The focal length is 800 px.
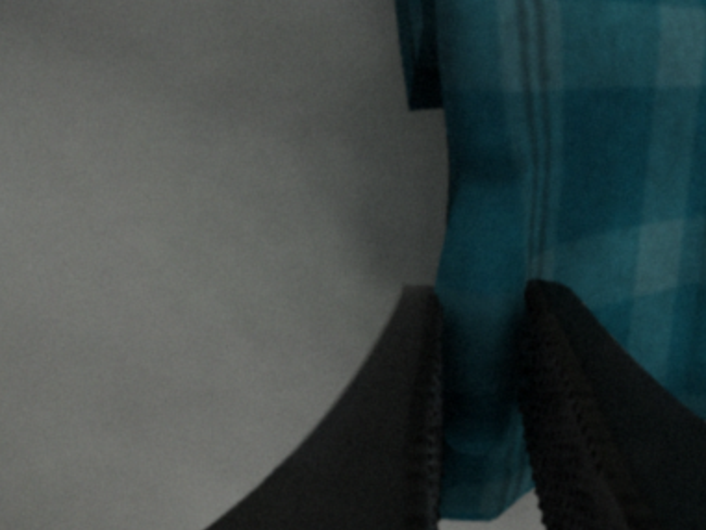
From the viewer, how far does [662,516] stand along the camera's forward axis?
64mm

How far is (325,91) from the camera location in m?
0.18

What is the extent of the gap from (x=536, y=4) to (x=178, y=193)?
0.10 m

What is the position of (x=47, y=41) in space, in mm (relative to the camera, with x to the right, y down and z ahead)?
(-70, -52, 189)

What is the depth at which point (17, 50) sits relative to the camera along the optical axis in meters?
0.19

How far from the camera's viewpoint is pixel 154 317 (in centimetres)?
20.4

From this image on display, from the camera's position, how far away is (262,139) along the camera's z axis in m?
0.18

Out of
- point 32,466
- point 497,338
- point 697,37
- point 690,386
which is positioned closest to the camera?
point 497,338

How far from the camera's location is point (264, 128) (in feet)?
0.60

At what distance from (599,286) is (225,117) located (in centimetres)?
9.3

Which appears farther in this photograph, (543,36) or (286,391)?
(286,391)

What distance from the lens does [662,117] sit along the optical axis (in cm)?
14.3

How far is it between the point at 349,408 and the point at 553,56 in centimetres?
6.8

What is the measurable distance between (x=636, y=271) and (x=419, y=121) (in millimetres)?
58

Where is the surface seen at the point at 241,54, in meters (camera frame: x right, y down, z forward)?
(-0.025, -0.047, 0.180)

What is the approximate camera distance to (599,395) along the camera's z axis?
8.6cm

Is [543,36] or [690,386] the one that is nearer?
[543,36]

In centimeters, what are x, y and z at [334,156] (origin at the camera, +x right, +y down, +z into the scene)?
(-0.4, -2.5, 18.3)

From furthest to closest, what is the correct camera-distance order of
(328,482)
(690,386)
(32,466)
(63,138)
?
1. (32,466)
2. (63,138)
3. (690,386)
4. (328,482)

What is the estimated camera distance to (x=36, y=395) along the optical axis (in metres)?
0.22

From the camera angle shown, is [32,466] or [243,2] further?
[32,466]

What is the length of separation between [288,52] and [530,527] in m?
0.13
